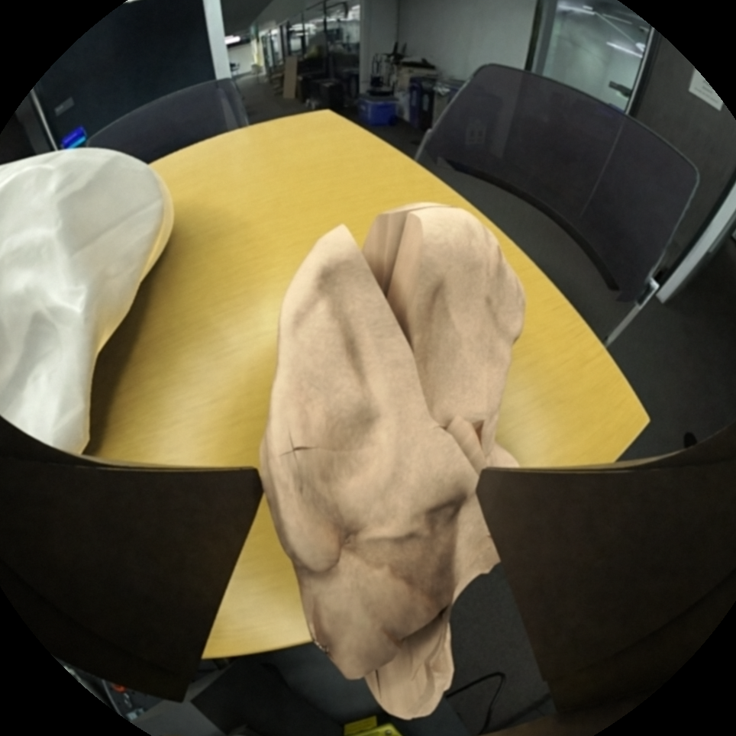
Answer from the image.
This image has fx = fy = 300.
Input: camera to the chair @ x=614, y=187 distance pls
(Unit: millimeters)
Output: 311 millimeters
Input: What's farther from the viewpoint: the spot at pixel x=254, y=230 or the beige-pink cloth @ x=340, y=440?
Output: the spot at pixel x=254, y=230
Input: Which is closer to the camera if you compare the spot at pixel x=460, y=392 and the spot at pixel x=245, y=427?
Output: the spot at pixel x=460, y=392
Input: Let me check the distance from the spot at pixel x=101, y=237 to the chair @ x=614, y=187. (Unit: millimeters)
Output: 651 millimeters
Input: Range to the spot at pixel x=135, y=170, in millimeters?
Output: 153 millimeters
